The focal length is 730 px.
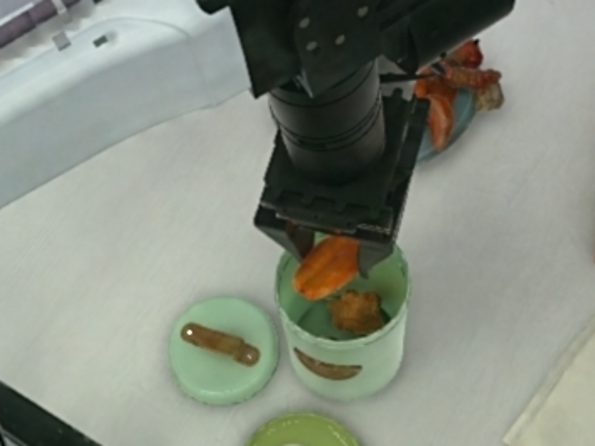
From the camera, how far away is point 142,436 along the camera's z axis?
66.6 cm

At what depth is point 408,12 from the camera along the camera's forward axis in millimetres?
345

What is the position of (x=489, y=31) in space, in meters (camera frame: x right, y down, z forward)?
(0.210, -0.210, 0.865)

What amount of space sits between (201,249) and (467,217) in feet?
0.896

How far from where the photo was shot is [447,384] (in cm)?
67.0

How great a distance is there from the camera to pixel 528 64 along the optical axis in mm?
837

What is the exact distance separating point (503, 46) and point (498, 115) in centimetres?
9.3

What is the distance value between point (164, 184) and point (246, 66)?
0.524 m

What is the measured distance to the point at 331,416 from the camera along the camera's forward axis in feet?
2.175

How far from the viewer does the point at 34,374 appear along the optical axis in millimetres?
706

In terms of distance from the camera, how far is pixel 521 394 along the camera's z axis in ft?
2.167

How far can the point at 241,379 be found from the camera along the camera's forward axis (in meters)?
0.664

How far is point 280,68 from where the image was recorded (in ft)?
1.009

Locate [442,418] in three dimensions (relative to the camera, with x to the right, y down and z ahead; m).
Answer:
(0.130, 0.179, 0.655)

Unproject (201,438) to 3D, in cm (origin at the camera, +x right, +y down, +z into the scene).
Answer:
(-9.2, 20.4, 66.1)
